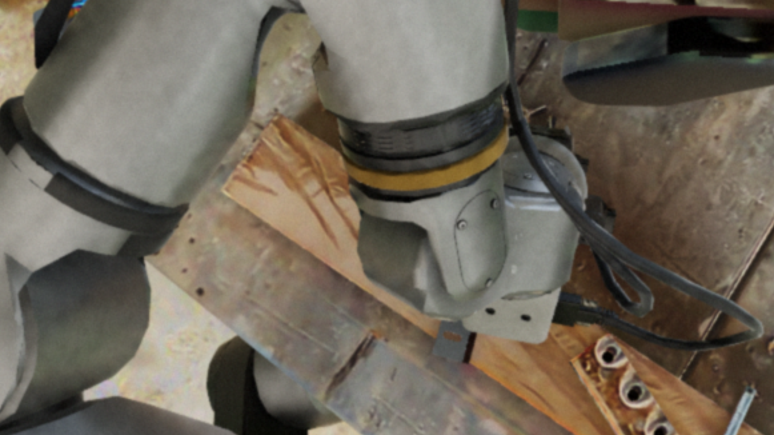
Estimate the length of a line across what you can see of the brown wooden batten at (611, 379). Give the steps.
True span ≈ 6.1 cm
Edge pixels: (574, 434), (633, 348)
Apparent span = √((633 − 574)² + (434 − 348)²) = 104 px
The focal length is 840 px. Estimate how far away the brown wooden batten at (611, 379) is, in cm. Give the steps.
Depth = focal length × true span / apparent span = 840 × 6.1 / 104 = 49.3 cm
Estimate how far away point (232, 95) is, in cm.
26.8
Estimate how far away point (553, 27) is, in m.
0.500
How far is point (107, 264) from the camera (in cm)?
30.3
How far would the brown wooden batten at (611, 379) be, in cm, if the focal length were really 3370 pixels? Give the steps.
Depth = focal length × true span / apparent span = 3370 × 6.1 / 104 = 197.7 cm
